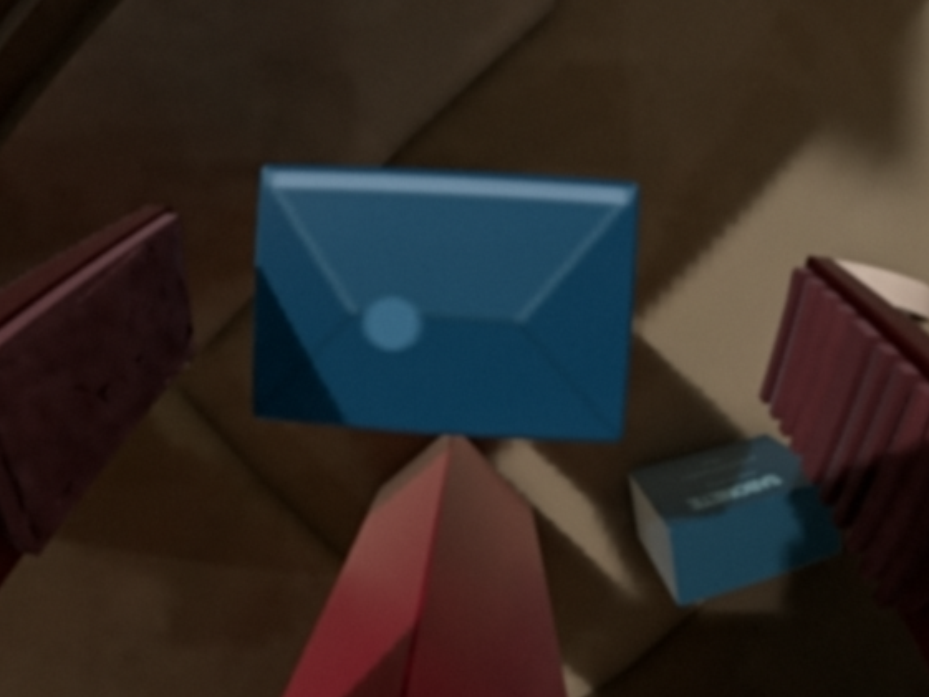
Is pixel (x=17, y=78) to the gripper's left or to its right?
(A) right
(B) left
B
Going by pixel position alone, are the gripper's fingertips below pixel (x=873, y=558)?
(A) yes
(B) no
B
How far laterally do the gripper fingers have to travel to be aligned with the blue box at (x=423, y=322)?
left by 0.4 in
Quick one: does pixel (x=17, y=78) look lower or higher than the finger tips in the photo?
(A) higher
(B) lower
A
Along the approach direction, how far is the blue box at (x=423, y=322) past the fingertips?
0.3 in
